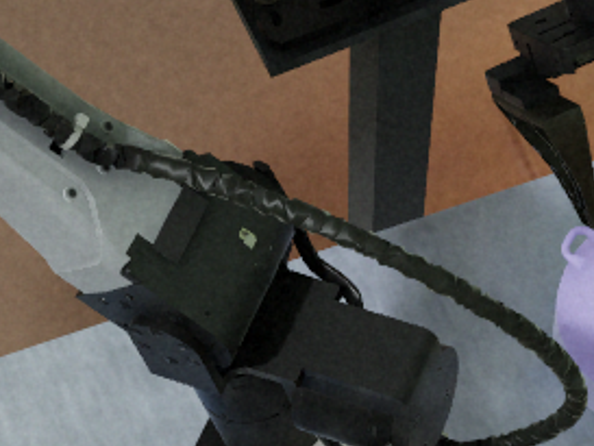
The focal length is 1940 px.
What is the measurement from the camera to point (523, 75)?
0.904 m

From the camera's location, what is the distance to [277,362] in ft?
2.785

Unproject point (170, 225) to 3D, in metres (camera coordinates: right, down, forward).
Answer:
(-0.052, 0.001, 0.803)

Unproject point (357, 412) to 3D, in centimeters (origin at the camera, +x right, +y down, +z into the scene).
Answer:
(2.7, 8.3, 85.5)

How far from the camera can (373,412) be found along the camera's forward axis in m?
0.852

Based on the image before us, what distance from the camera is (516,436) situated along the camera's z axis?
2.951ft

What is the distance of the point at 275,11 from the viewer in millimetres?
1183

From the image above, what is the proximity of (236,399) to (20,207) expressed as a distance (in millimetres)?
154

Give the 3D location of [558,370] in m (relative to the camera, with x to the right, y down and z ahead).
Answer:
(0.108, 0.061, 0.800)

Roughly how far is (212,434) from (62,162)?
0.788 feet

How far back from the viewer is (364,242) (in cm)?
75.4

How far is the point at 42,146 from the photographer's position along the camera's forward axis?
777mm

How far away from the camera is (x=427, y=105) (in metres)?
1.357

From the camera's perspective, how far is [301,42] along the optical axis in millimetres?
1182
